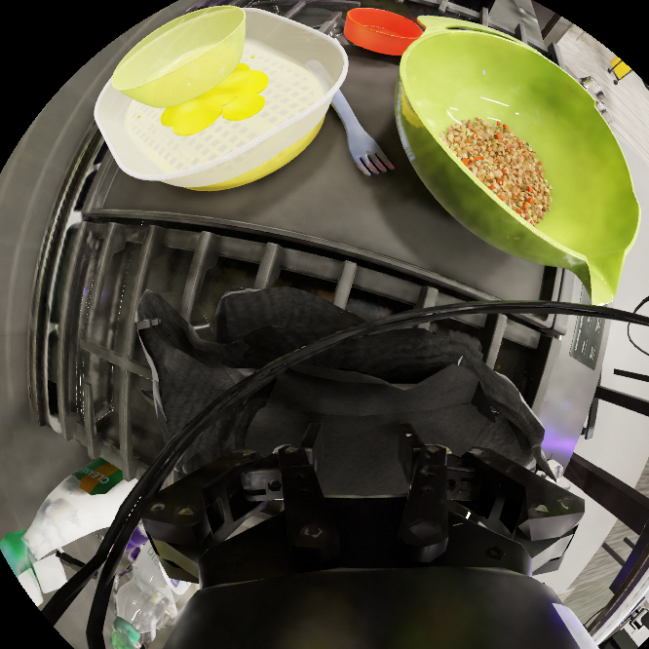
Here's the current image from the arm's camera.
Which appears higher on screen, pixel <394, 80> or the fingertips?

In the frame, pixel <394, 80> appears higher than the fingertips.

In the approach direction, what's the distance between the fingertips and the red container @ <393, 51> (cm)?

The red container @ <393, 51>: 1.7 cm.

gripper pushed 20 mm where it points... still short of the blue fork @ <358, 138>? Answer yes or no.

yes

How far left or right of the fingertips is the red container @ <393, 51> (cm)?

Best guess: 3.1 cm to the right.

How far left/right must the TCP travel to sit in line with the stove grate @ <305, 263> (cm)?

4.0 cm to the left or so.

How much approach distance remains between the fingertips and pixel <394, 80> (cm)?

3.9 cm more.

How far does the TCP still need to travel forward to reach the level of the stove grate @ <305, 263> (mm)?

49 mm forward.

